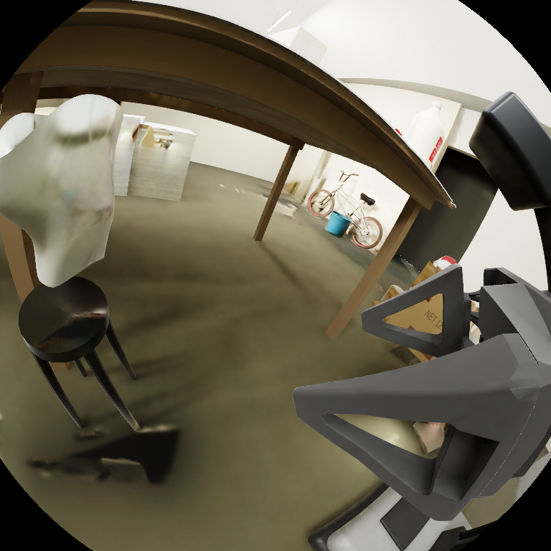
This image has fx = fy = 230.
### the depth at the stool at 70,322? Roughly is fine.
24 cm

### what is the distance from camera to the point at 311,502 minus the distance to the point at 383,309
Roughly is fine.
30 cm

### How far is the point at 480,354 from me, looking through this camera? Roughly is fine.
4 cm

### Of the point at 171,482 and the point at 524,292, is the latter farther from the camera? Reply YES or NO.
NO

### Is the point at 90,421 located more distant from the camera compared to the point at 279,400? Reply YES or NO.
NO

